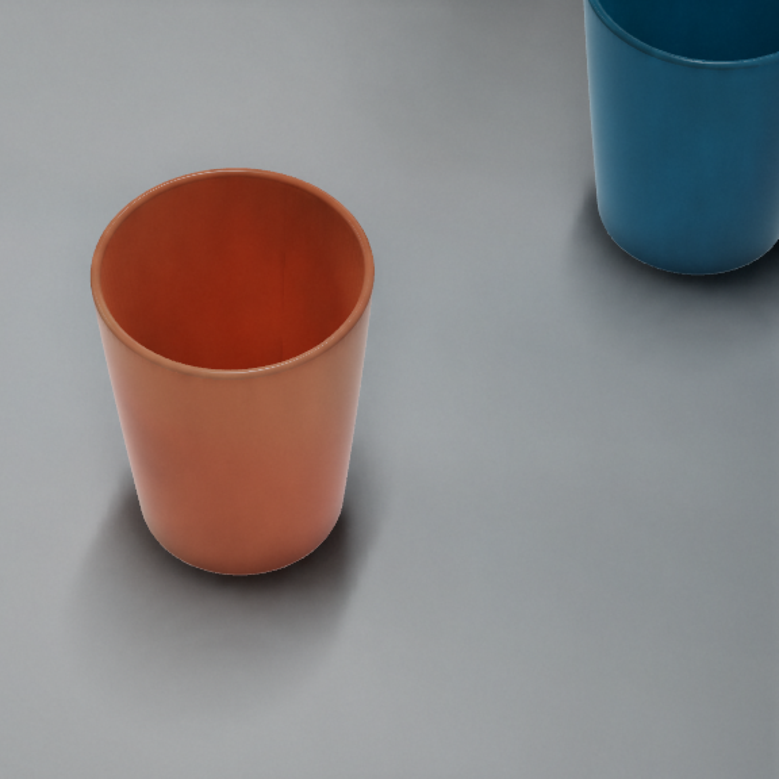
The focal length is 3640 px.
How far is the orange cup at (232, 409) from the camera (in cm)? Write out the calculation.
True size ≈ 6.2 cm
Opposite edges: (232, 167), (232, 574)
Apparent size = 574 - 167 = 407 px
Depth = focal length × true size / apparent size = 3640 × 6.2 / 407 = 55.4 cm
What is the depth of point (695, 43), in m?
0.594
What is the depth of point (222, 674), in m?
0.541
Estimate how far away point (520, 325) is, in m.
0.585
